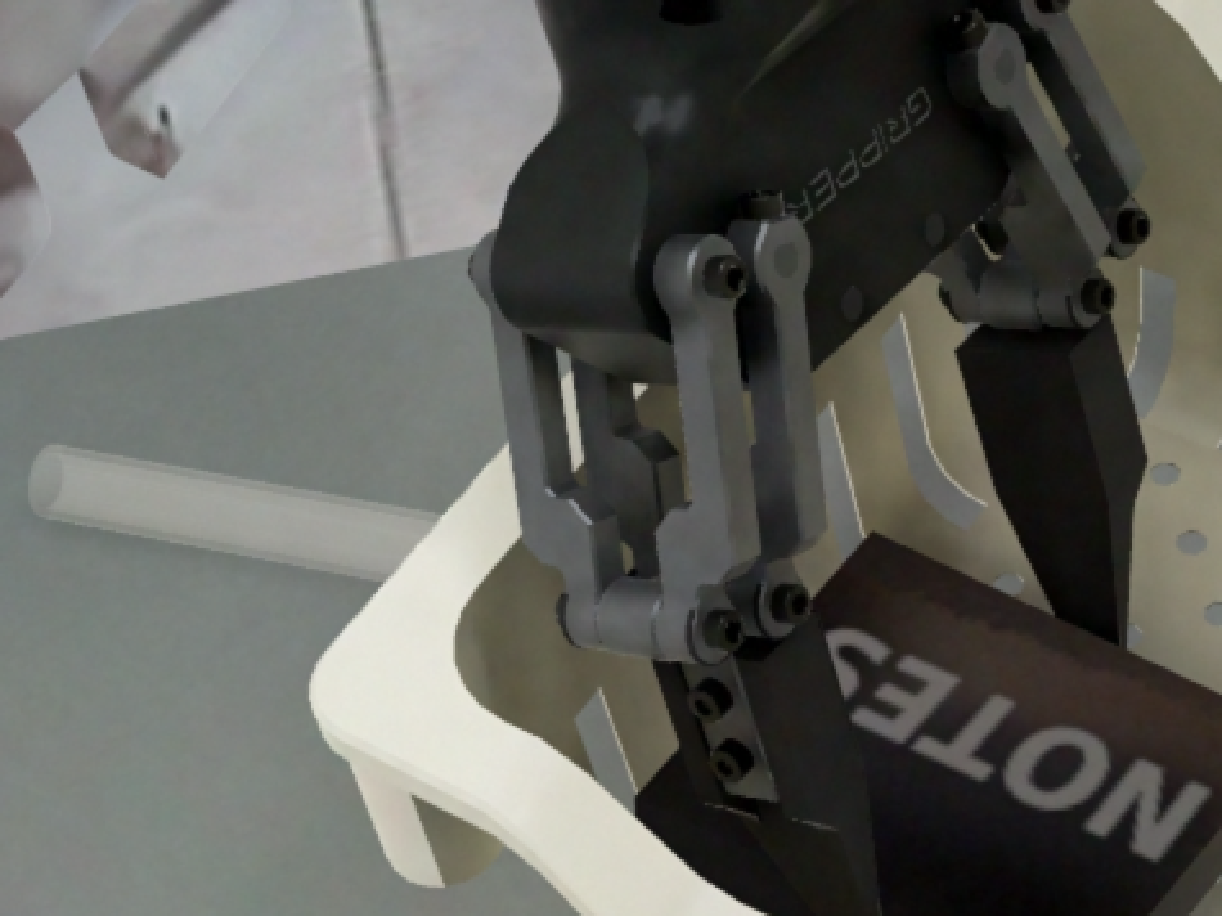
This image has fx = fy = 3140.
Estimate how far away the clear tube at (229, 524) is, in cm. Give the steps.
Physical span ~ 1.3 cm
Edges: (225, 553), (238, 479)
Apparent span = sqrt((238 - 225)**2 + (553 - 479)**2) = 75 px
Distance = focal length * physical span / apparent span = 3140 * 1.3 / 75 = 54.4 cm
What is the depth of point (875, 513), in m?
0.518
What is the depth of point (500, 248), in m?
0.387
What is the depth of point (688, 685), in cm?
41.5
